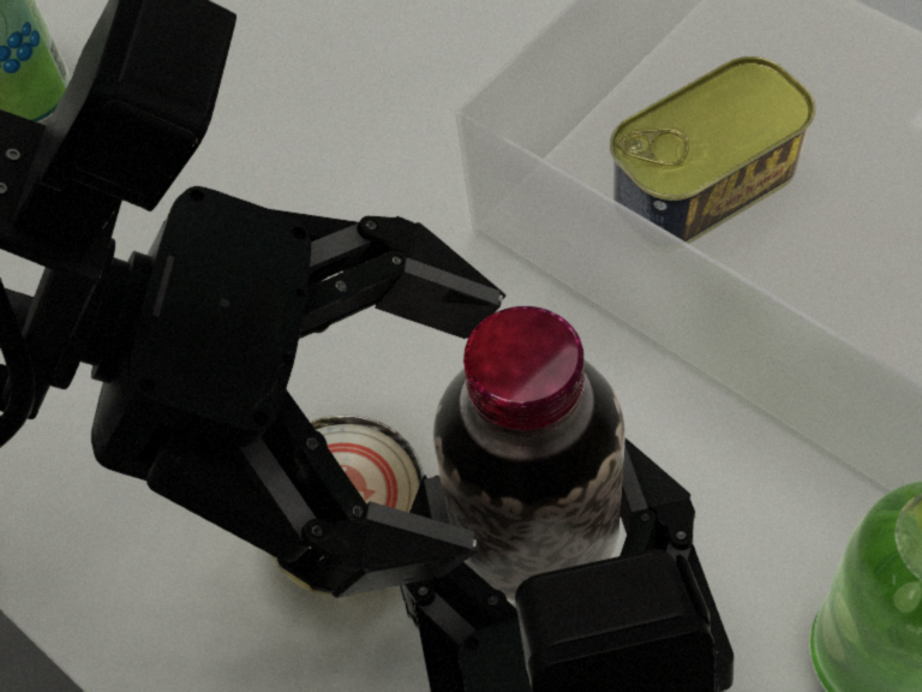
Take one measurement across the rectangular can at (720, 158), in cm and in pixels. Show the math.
Physical span ~ 7.1 cm
Edge pixels: (678, 88), (749, 207)
Span in pixels = sqrt((749 - 678)**2 + (207 - 88)**2) = 139 px
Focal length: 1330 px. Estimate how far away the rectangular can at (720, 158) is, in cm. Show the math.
Depth = focal length * physical span / span in pixels = 1330 * 7.1 / 139 = 67.9 cm
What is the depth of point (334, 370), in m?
0.661
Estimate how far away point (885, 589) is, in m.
0.465
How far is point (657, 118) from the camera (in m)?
0.664
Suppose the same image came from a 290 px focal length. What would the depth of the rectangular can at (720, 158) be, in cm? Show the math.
Depth = focal length * physical span / span in pixels = 290 * 7.1 / 139 = 14.8 cm
